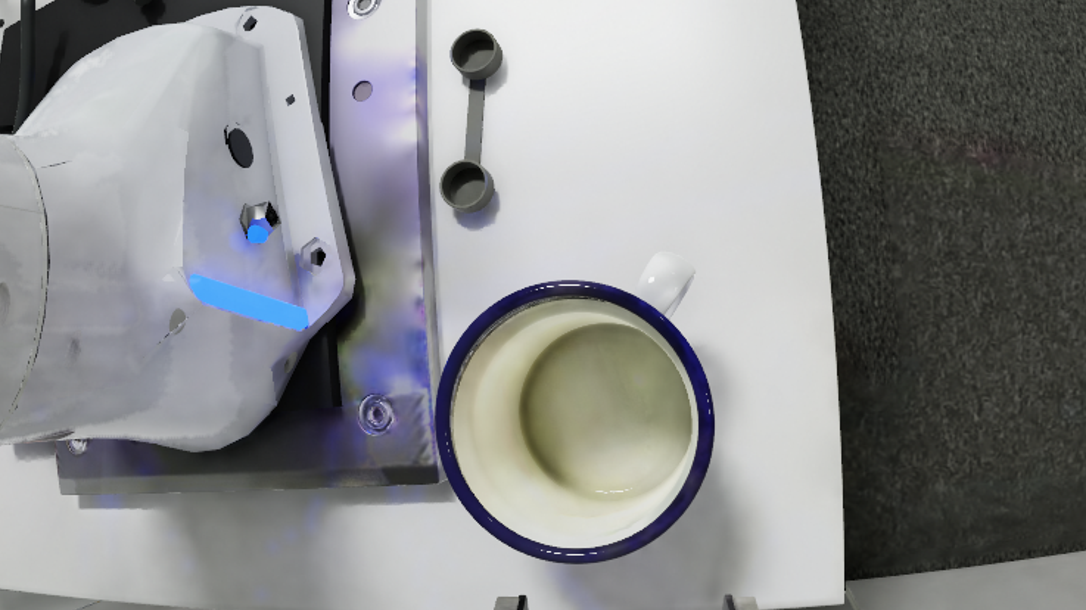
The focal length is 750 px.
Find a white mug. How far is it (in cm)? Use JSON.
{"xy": [573, 448], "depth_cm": 32.5}
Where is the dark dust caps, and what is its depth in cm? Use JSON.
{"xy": [476, 62], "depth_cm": 31.9}
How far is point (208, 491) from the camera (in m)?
0.339
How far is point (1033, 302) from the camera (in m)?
0.983
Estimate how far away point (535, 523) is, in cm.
26.0
